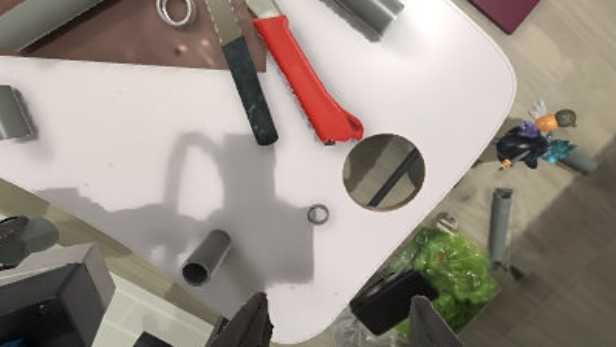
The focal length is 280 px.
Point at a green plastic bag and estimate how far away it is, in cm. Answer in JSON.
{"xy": [471, 282], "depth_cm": 51.5}
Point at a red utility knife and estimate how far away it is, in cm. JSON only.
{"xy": [310, 84], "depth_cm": 22.1}
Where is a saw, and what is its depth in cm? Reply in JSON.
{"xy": [239, 51], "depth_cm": 22.5}
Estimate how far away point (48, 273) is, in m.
0.112
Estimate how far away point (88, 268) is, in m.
0.123
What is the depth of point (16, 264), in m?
0.182
